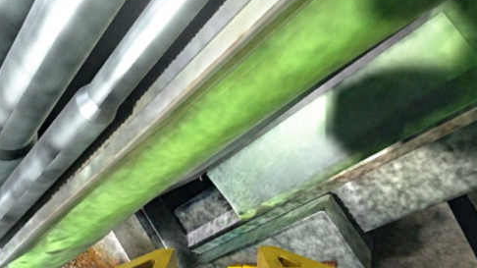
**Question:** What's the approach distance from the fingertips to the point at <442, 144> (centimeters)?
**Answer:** 19.2 centimeters

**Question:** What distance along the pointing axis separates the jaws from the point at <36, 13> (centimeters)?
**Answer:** 1.0 centimeters

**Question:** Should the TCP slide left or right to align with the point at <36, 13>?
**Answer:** left

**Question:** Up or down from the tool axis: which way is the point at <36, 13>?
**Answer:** up

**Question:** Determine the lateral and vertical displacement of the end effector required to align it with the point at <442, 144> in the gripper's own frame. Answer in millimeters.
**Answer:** 226 millimeters to the right; 58 millimeters down

